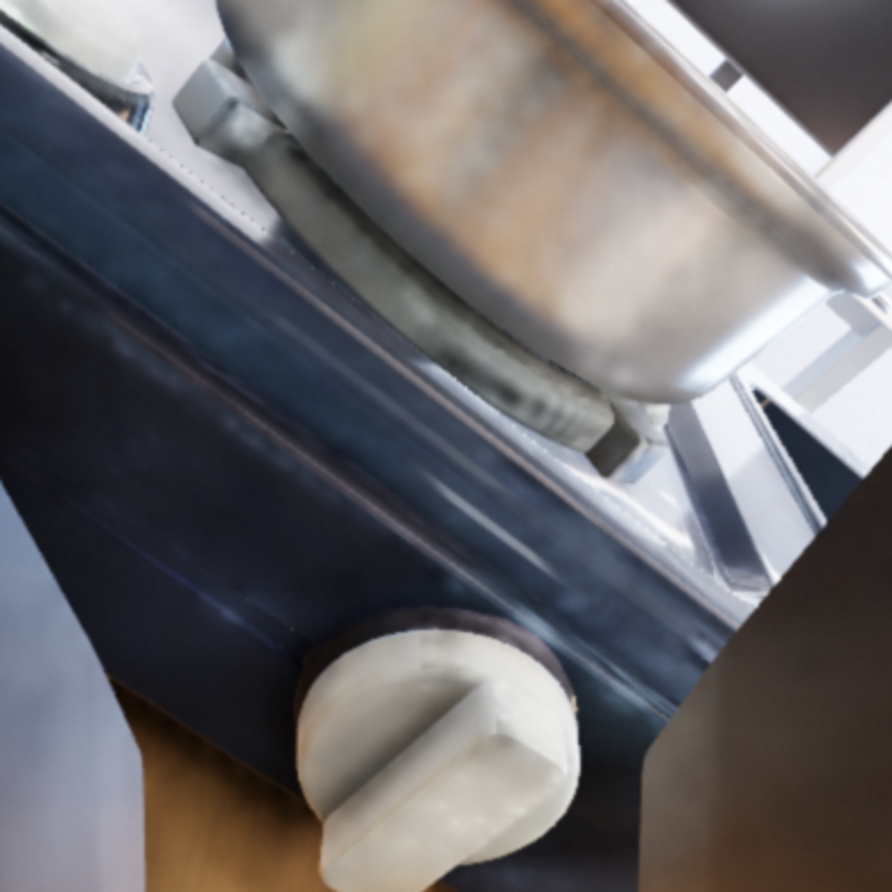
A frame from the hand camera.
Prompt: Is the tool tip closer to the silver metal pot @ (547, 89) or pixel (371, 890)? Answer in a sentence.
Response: Go with pixel (371, 890).

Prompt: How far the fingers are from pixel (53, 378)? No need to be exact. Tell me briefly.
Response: 2 in away.

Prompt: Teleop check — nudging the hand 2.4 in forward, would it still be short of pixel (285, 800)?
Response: No.

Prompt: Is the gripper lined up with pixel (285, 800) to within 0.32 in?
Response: No.

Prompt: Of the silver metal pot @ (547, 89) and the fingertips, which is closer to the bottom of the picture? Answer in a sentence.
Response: The fingertips are closer to the bottom edge than the silver metal pot @ (547, 89).

